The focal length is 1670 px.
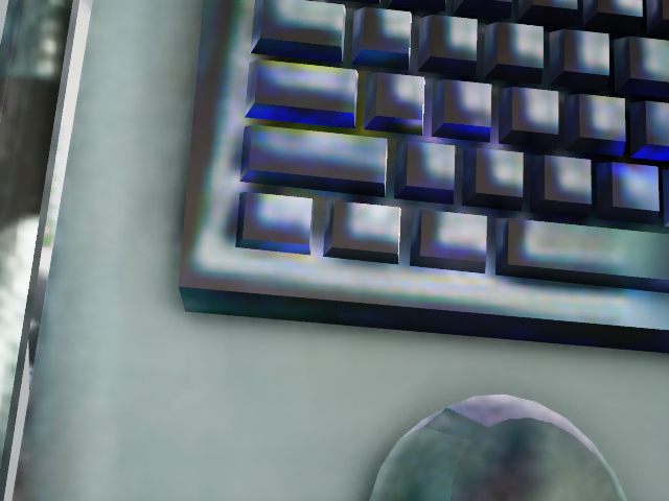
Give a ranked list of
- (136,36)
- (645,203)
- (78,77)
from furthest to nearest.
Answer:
1. (78,77)
2. (136,36)
3. (645,203)

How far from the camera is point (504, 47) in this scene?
473 millimetres

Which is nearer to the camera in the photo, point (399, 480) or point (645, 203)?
point (399, 480)

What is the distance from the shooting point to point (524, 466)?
39.8 cm

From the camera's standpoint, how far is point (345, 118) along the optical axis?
0.46 m

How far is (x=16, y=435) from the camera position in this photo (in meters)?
1.30

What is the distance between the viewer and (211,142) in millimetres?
461

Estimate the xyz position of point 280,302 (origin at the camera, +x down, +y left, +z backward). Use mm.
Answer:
(14, 14, -448)

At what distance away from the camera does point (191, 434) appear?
1.436 feet

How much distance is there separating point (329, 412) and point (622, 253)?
0.298ft

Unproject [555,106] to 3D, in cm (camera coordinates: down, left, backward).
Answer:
(-4.0, -6.2, -46.9)

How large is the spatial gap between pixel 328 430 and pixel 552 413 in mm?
61

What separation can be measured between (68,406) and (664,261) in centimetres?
16.5

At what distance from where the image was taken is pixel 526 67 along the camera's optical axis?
47.1cm

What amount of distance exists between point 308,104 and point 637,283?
10.2 cm

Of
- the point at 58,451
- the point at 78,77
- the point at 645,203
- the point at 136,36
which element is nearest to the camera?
the point at 58,451

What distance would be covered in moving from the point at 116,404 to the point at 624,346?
0.463ft

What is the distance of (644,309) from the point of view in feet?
1.50

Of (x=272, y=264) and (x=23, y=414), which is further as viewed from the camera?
(x=23, y=414)

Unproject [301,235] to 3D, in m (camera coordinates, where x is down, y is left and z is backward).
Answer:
(-0.004, 0.009, -0.446)

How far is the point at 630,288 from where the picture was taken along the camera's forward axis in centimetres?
46.0

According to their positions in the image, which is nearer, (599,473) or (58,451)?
(599,473)

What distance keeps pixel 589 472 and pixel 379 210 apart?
0.312 feet
